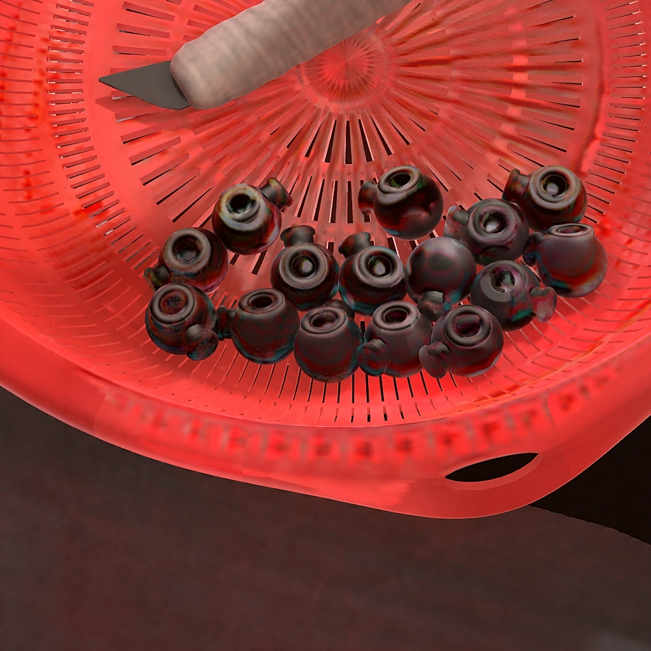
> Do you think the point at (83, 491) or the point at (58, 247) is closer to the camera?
The point at (58, 247).
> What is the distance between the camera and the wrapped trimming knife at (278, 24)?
0.50 meters.
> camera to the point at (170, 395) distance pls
0.44 meters.
